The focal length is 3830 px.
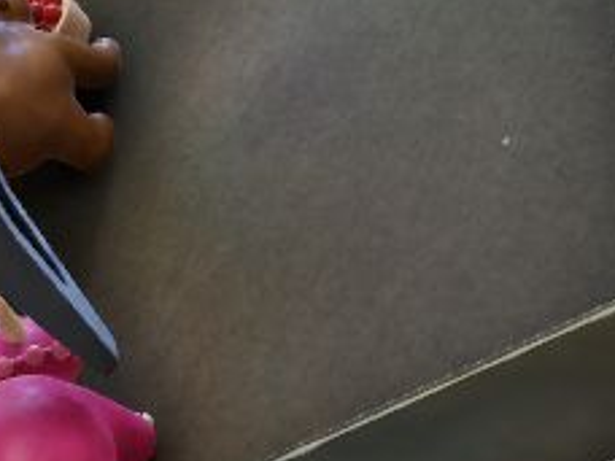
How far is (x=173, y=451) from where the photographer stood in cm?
64.7

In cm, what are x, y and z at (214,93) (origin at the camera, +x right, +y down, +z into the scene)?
(-1.7, -2.4, 68.3)

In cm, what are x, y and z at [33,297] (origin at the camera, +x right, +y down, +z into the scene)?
(-4.4, 1.1, 61.1)

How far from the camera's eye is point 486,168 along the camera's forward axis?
63.1 centimetres

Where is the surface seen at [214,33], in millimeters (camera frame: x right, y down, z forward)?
(-17, -35, 691)

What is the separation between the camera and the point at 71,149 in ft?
2.259

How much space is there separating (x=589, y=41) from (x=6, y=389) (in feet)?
0.368

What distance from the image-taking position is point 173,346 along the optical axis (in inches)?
25.94

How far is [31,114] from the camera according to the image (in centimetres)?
68.4

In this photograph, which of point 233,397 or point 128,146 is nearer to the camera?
point 233,397

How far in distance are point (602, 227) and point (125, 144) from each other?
117 mm

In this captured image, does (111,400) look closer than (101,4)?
Yes

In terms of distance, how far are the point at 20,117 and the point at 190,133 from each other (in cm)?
3.0

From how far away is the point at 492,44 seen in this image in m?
0.644

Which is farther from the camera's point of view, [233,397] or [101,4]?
[101,4]

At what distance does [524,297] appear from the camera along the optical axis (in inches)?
24.08

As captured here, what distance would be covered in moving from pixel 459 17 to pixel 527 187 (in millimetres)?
42

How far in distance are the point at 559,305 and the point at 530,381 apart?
4.1cm

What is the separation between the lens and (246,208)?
2.177ft

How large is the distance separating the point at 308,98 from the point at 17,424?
0.082 m

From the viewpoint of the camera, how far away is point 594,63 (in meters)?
0.626
